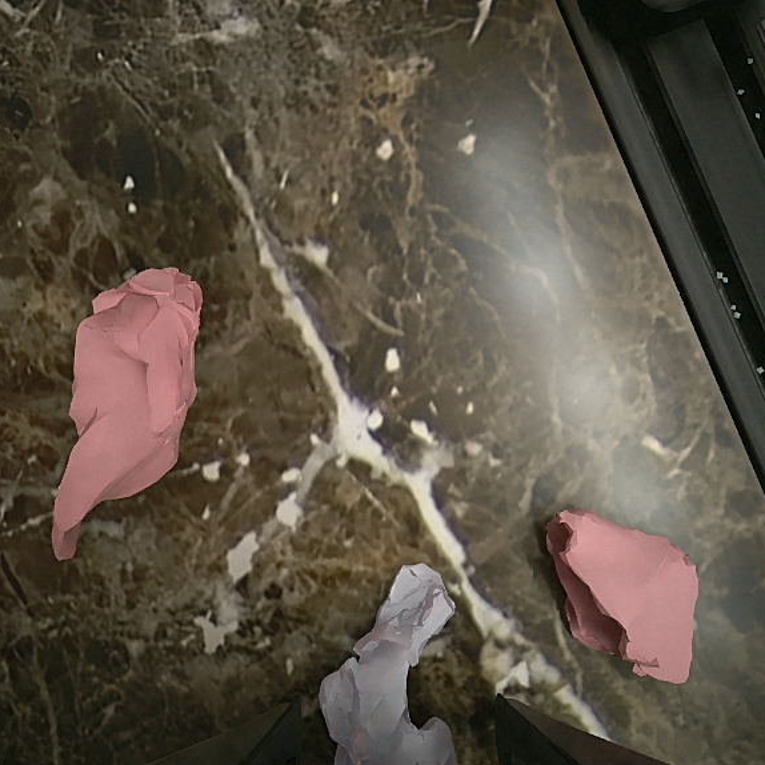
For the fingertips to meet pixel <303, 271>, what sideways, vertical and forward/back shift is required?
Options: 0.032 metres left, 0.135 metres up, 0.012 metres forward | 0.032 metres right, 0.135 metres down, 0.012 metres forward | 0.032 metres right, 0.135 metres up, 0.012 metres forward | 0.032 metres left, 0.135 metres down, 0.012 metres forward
0.032 metres left, 0.135 metres up, 0.012 metres forward
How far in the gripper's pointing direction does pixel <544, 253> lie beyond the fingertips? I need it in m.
0.012 metres
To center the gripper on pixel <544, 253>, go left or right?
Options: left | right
right
